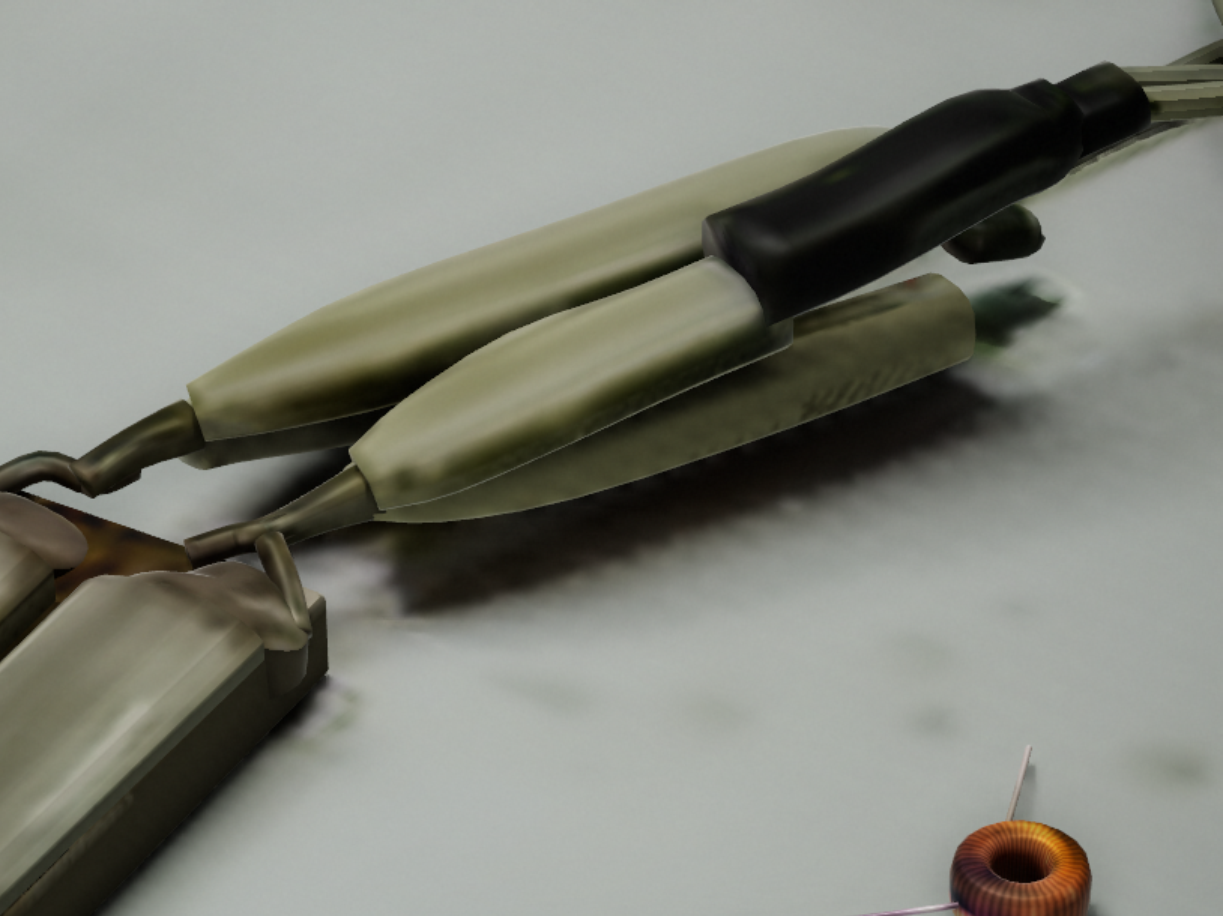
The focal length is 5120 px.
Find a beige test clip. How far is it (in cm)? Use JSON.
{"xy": [735, 349], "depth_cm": 49.1}
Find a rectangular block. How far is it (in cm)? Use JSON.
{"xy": [83, 708], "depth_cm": 45.8}
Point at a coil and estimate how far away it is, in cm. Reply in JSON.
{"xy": [1040, 891], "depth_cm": 44.7}
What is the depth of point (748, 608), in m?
0.492
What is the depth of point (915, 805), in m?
0.468
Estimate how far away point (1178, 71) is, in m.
0.511
